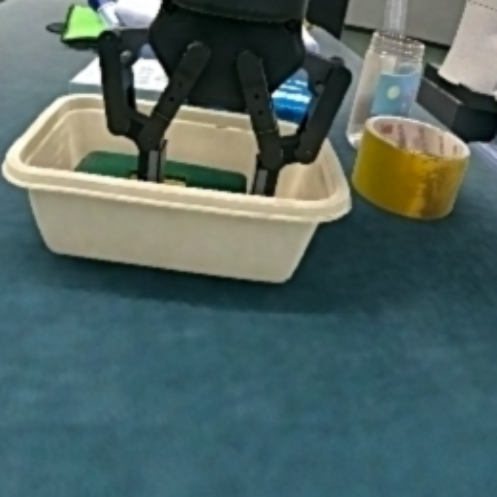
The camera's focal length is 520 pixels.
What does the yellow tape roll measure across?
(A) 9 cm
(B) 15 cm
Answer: A
